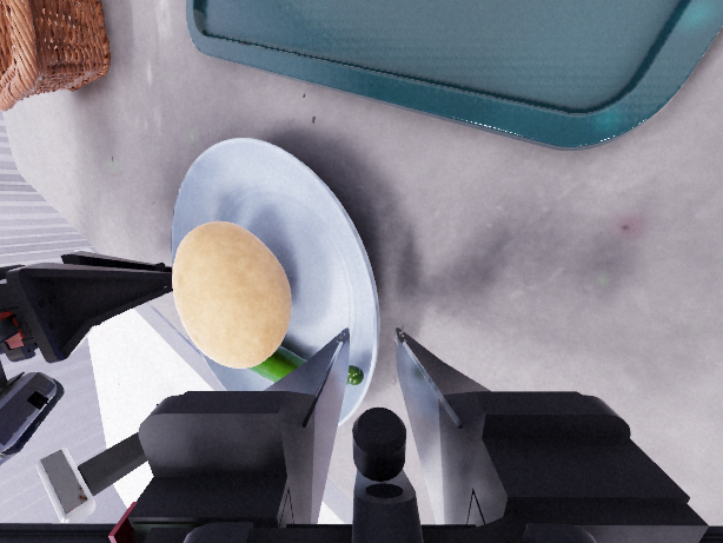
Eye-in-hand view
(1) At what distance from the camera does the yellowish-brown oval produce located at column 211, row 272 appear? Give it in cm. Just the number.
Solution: 14.4
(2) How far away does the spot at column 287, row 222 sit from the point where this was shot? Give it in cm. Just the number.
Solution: 18.2
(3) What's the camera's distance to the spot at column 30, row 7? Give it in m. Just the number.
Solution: 0.210
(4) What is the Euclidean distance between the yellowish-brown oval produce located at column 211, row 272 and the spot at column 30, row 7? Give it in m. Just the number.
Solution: 0.269
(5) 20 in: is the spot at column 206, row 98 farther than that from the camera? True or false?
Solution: false
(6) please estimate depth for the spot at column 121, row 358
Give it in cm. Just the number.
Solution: 46.0
